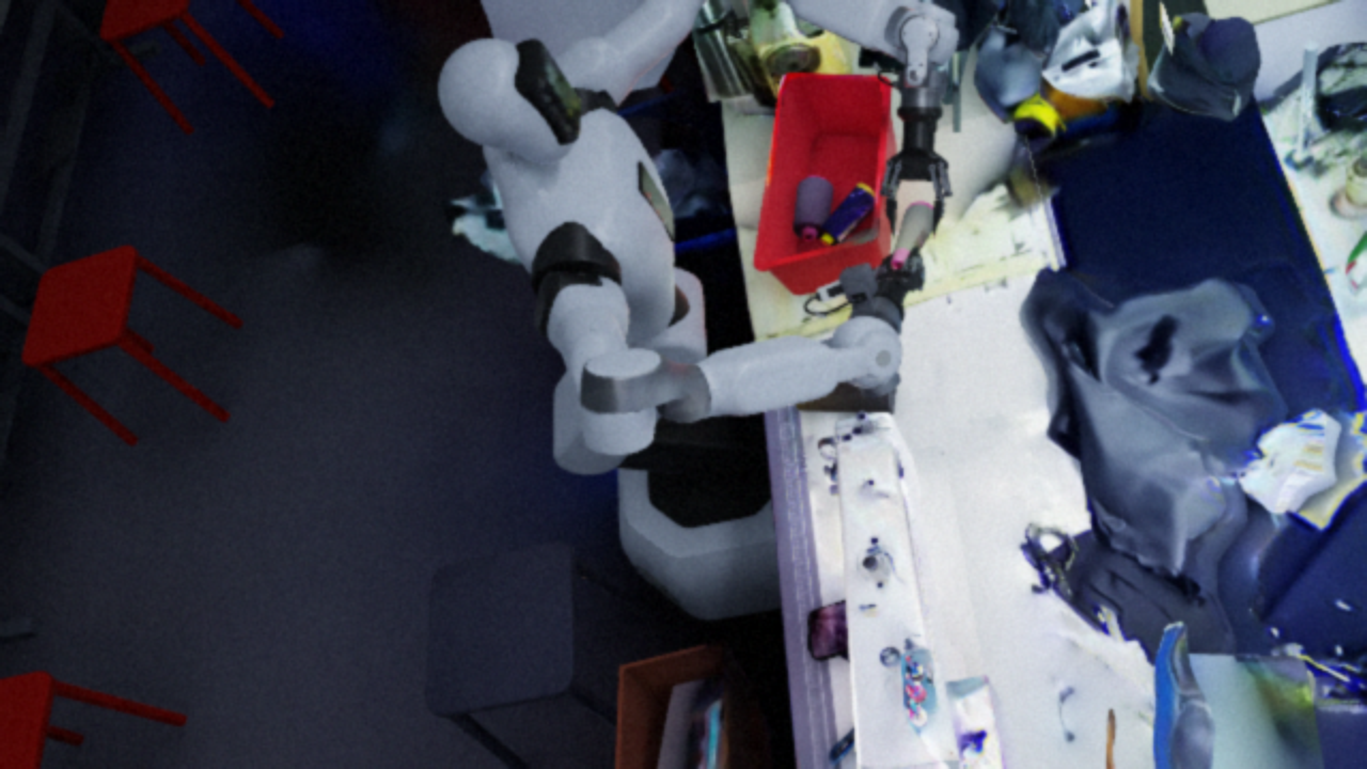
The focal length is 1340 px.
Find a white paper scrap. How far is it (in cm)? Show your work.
Location: (1286, 477)
Edges: (1271, 429), (1317, 492)
Apparent span = √((1317 - 1271)² + (492 - 429)²) = 78 px
Physical span ≈ 10.9 cm
Depth = focal length · physical span / apparent span = 1340 · 10.9 / 78 = 187.3 cm
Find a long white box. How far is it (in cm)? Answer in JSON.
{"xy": [921, 545], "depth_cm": 186.9}
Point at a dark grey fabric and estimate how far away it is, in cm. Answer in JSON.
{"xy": [1135, 584], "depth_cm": 191.8}
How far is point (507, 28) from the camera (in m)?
3.392
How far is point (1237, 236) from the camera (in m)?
2.157
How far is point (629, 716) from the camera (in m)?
2.214
